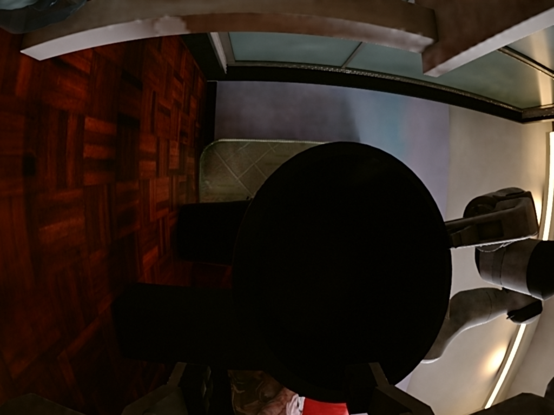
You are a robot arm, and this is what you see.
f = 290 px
(1) Could you tell me how far to the left or right the basin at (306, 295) is from the fingers?
(A) right by 0.036 metres
(B) left by 0.036 metres
Solution: (A)
(2) Along the direction of approach, how far does the basin lie ahead of the tips?
(A) 0.114 metres
(B) 0.220 metres
Solution: (B)
(3) What's the distance between the gripper's fingertips and the spot at (32, 294)?
(A) 0.377 metres
(B) 0.177 metres
Solution: (A)
